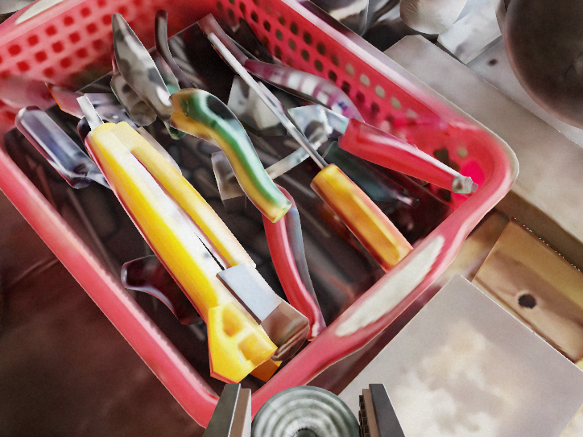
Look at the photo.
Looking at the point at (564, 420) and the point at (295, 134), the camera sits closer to the point at (564, 420).
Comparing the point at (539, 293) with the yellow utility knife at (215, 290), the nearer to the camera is the yellow utility knife at (215, 290).
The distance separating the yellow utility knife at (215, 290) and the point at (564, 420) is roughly 15.9 cm.
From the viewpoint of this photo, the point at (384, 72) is 36.6 cm away.
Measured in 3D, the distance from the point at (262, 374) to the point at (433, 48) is 25.3 cm.
